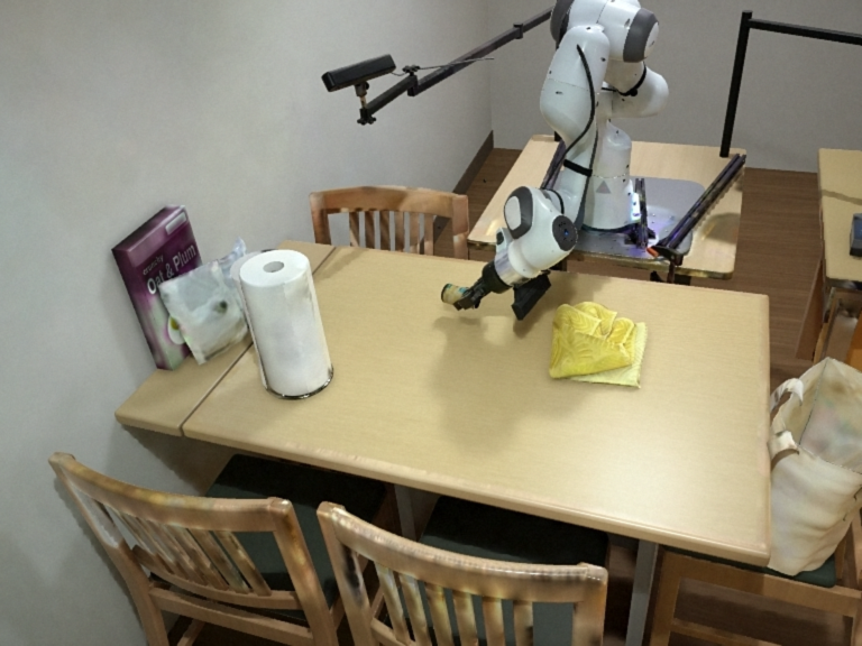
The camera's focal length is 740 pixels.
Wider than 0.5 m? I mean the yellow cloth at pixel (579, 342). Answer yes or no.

no

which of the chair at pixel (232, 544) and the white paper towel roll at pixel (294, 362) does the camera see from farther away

The white paper towel roll, by depth.

